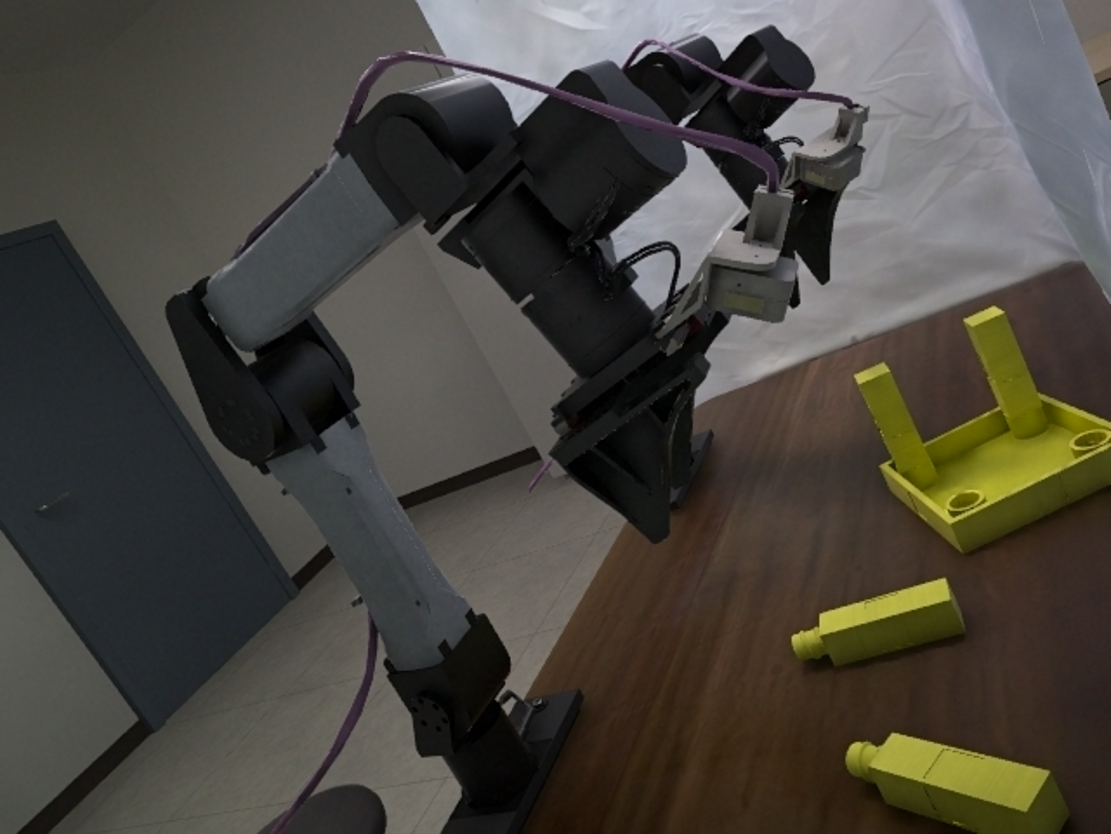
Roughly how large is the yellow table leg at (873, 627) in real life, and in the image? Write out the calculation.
Real size: about 12.6 cm
Edge pixels: (795, 650), (958, 604)
Size in pixels = sqrt((958 - 795)^2 + (650 - 604)^2) = 169 px
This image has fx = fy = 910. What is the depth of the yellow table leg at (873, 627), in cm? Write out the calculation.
Distance from the camera = focal length * real size / size in pixels = 910 * 12.6 / 169 = 67.8 cm
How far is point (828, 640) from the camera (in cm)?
69.5
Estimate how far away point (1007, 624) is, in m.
0.648
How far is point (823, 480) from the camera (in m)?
1.007
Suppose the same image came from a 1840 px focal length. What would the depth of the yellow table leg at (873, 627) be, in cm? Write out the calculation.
Distance from the camera = focal length * real size / size in pixels = 1840 * 12.6 / 169 = 137.2 cm
